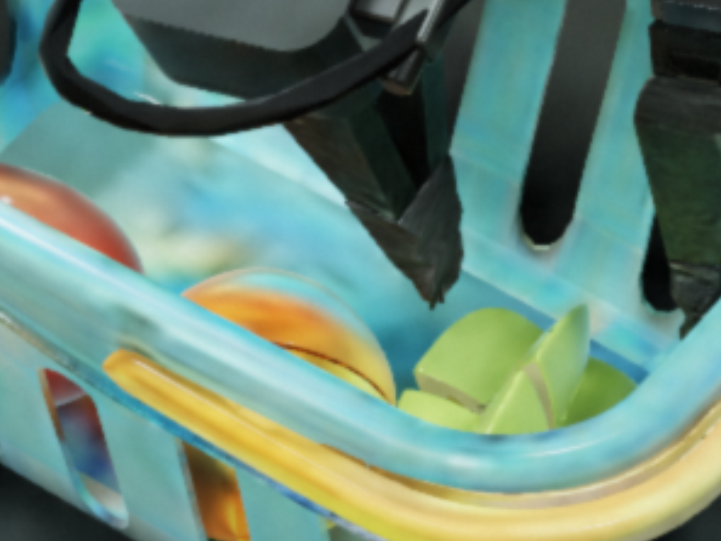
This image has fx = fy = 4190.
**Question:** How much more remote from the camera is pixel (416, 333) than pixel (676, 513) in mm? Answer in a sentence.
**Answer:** My estimate is 179 millimeters.

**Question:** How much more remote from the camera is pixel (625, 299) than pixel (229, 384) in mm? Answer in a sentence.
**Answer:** My estimate is 171 millimeters.

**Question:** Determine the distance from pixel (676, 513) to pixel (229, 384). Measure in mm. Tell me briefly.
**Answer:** approx 83 millimeters

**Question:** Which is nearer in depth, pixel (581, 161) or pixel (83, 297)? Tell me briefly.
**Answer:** Going with pixel (83, 297).

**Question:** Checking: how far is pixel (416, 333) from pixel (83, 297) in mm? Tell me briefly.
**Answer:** Approximately 174 millimeters.

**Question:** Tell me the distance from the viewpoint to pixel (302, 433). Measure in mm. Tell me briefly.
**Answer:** Estimated at 748 millimeters.

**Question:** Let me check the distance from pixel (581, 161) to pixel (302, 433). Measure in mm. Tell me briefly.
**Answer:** ~225 millimeters

